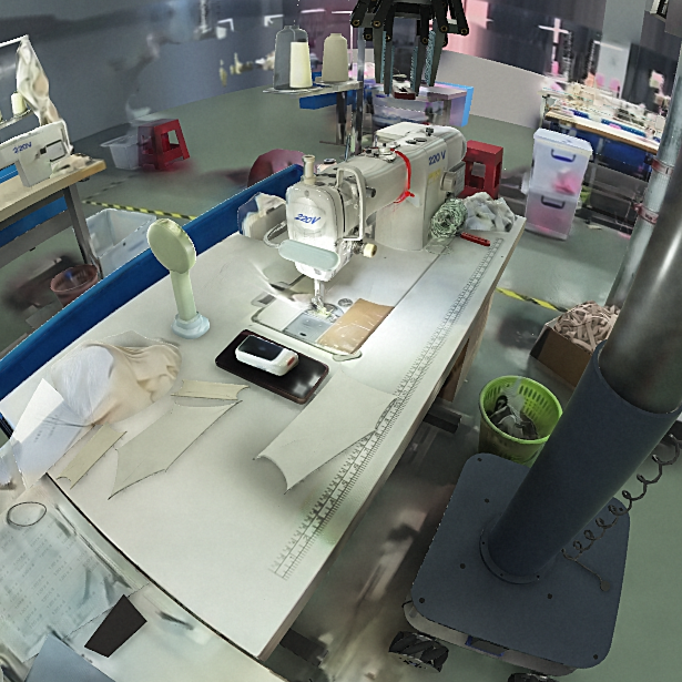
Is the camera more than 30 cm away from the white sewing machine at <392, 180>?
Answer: yes
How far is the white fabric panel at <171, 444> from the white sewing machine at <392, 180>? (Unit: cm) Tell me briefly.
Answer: Around 49.3 cm.
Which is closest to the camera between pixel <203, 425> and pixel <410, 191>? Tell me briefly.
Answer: Pixel <203, 425>.
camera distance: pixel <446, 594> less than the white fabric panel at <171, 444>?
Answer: no
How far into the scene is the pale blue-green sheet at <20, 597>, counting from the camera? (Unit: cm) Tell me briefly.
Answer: Maybe 32.2 cm.
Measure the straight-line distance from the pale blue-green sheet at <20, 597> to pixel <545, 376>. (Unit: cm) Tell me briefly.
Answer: Roughly 180.5 cm in a straight line.
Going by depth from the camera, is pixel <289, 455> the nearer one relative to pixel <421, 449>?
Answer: yes
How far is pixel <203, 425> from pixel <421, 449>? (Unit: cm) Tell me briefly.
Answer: ~102.7 cm
